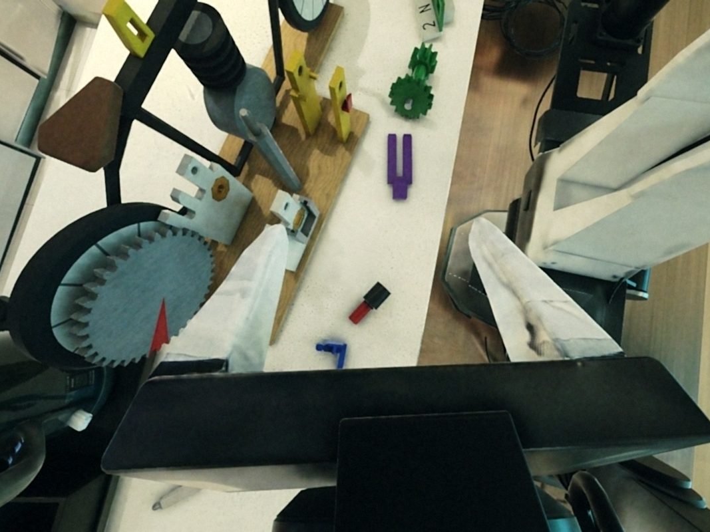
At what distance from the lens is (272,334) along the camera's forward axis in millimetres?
369

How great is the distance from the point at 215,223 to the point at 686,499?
1.721 feet

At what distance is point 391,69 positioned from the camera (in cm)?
41.6

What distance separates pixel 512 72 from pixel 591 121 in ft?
4.151

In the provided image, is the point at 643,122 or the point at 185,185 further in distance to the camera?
the point at 185,185

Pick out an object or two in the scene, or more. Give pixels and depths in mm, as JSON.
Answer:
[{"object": "model two-wheeler", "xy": [283, 147], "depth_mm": 398}, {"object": "purple forked block", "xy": [400, 183], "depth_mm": 387}, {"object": "black red peg", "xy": [375, 292], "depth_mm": 329}, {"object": "shaft", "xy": [163, 505], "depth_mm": 354}, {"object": "blue l-shaped bracket", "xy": [339, 348], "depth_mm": 355}]

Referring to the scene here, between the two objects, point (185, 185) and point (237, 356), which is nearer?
point (237, 356)

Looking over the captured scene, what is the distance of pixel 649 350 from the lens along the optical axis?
1.124 metres

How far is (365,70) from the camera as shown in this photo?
16.48 inches

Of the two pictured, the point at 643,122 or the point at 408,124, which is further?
the point at 408,124

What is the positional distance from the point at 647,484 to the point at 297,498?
334mm

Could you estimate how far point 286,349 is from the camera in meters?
0.378

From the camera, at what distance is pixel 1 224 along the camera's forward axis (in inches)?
51.02

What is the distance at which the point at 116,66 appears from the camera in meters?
0.441

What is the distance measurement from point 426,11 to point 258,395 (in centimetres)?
58.0

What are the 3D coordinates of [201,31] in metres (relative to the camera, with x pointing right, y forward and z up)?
(-0.136, 0.245, 0.210)

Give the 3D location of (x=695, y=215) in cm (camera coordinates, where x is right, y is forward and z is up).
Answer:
(31.8, 22.2, 4.7)

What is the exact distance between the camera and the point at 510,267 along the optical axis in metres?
0.091
